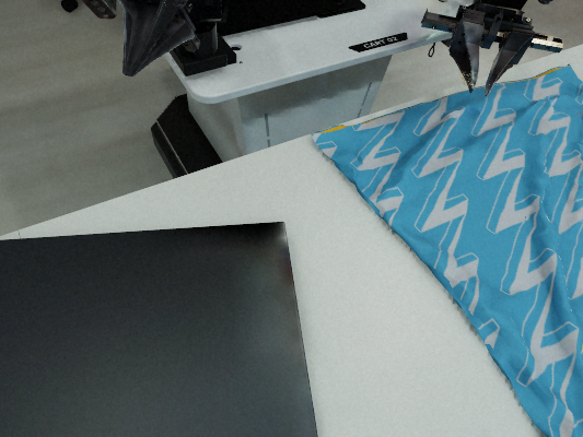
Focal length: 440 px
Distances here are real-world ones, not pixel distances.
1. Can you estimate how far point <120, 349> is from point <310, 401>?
17 cm.
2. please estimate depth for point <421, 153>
58 cm.
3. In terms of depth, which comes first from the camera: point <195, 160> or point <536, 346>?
Point <536, 346>.
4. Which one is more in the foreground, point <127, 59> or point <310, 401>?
Point <310, 401>.
